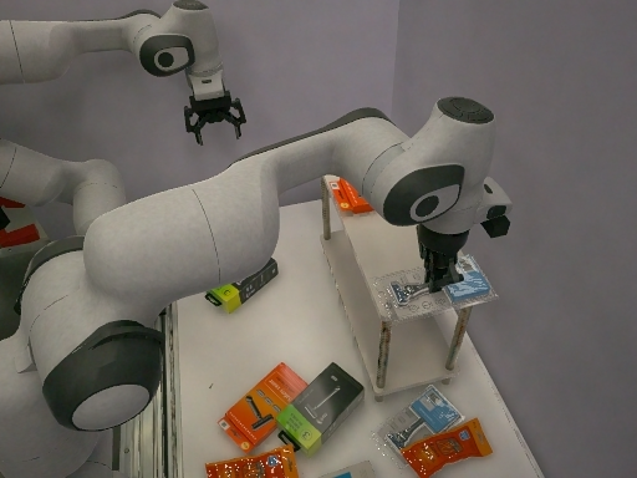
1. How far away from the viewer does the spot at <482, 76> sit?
93.4 centimeters
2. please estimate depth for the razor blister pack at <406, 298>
81.3 centimeters
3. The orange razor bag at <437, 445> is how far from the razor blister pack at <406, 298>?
39.6 centimeters
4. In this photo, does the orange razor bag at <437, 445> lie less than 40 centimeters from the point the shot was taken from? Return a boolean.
false
